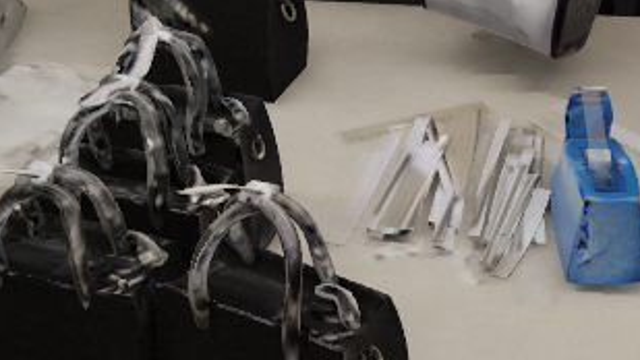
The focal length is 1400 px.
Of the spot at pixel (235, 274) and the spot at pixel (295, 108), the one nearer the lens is the spot at pixel (235, 274).
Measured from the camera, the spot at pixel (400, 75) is 6 ft away.
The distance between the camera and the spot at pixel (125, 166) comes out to 4 ft.
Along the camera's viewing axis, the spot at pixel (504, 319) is 4 ft out.
